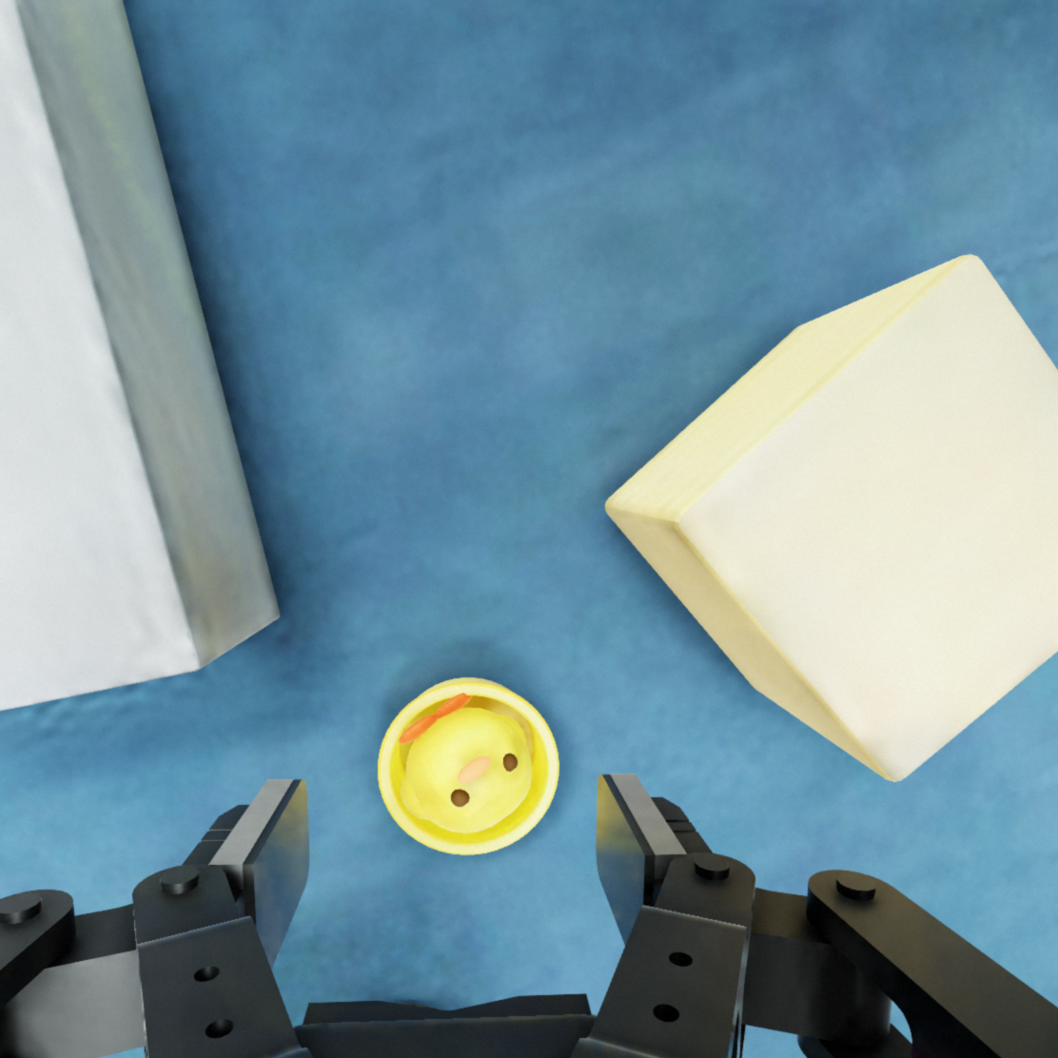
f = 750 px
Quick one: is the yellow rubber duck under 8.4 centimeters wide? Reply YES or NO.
YES.
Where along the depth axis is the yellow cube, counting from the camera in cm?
14.1 centimeters.
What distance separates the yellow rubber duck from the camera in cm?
18.3 centimeters.
